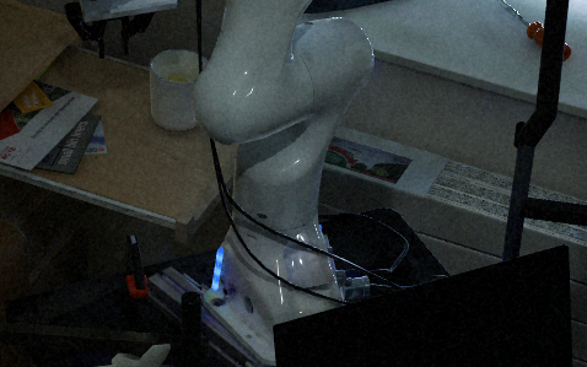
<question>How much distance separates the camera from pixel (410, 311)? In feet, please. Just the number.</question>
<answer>8.1</answer>
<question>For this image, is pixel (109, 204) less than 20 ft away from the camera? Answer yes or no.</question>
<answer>yes</answer>
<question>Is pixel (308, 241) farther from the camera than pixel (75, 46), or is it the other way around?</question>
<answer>pixel (75, 46)</answer>
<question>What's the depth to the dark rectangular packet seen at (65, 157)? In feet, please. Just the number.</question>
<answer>10.9</answer>
